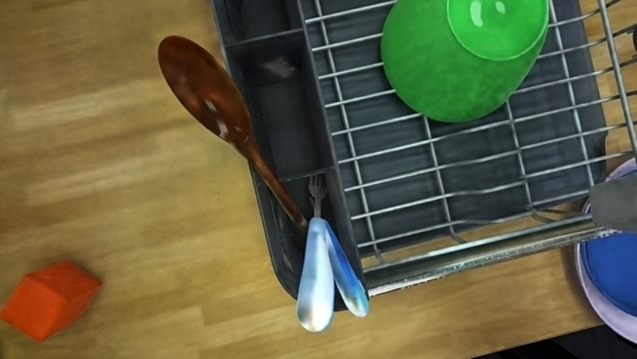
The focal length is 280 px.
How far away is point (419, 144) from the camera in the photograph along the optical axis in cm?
29.5

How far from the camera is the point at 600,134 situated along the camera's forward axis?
0.335 m

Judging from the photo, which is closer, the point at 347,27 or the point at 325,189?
the point at 325,189

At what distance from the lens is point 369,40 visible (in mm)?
309

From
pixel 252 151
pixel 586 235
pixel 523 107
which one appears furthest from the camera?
pixel 523 107

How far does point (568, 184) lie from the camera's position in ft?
1.090

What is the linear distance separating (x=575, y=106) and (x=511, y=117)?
0.069m

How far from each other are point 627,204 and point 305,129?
0.224m

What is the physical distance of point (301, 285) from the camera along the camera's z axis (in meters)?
0.188

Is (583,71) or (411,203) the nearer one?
(411,203)

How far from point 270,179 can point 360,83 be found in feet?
0.588

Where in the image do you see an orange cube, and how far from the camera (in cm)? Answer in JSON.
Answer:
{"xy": [40, 295], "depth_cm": 28.2}

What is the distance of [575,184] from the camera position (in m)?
0.333

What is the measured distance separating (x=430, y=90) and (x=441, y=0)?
72mm

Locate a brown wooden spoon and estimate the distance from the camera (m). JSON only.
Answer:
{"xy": [223, 109], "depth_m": 0.155}

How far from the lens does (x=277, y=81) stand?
274 mm

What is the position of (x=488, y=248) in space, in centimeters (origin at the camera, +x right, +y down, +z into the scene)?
(16.3, 6.6, 26.7)

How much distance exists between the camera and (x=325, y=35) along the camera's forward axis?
29.5 centimetres

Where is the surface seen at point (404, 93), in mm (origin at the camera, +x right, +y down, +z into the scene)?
(88, -89, 288)
